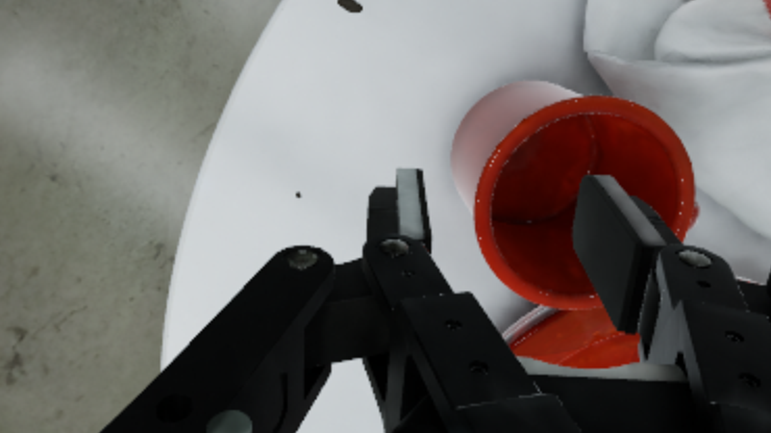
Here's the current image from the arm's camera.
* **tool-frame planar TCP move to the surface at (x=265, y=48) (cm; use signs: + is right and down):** [-9, 0]
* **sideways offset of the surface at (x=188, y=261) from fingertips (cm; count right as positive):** -13
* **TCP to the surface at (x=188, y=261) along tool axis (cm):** 14
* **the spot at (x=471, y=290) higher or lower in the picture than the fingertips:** lower
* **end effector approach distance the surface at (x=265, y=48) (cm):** 15
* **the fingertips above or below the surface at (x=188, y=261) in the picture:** above
